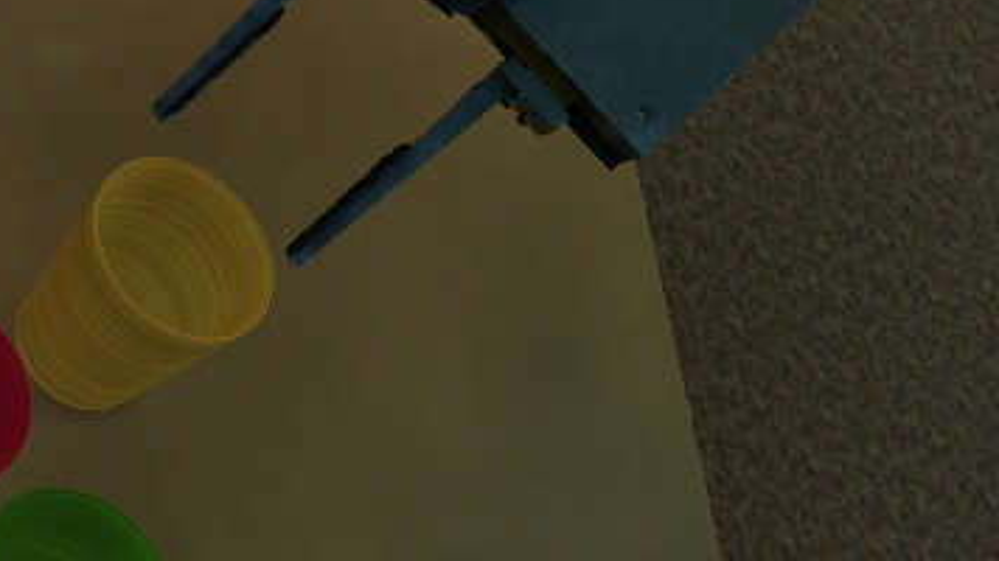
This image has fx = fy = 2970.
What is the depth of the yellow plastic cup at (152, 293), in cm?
110.8
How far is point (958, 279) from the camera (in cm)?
267.9
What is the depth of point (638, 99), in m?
0.938
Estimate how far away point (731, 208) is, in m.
2.569
